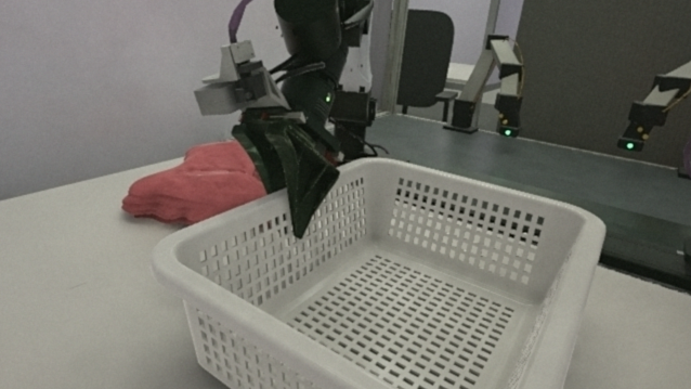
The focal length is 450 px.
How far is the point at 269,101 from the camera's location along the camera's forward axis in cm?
39.5

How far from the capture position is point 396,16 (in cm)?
151.9

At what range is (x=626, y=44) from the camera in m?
1.276

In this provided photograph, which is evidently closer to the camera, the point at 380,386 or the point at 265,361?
the point at 380,386

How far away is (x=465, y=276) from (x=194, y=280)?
33.9cm

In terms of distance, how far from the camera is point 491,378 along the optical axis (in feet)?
1.281

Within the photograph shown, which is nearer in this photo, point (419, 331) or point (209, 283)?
point (209, 283)

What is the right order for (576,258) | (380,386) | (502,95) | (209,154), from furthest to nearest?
1. (502,95)
2. (209,154)
3. (576,258)
4. (380,386)

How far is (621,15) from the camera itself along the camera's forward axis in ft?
4.150

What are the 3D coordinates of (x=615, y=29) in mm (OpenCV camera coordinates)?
(740, -461, 1279)

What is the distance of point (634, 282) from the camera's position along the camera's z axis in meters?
0.579

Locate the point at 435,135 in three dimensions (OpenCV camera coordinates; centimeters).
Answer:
(25.6, -17.5, 132.1)

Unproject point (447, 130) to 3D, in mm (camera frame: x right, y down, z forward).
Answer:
(308, -202, 1401)

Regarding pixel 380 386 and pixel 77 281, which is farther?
pixel 77 281

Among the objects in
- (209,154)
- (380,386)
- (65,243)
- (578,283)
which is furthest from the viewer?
(209,154)

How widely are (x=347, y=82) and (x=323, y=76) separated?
1.068ft

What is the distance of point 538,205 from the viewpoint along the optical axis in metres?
0.487

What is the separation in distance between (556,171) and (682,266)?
49.0 centimetres

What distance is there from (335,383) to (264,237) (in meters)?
0.206

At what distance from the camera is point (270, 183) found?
44.1cm

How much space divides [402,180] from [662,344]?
44.8 cm

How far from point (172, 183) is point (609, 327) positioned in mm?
520

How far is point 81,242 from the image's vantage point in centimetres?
51.7
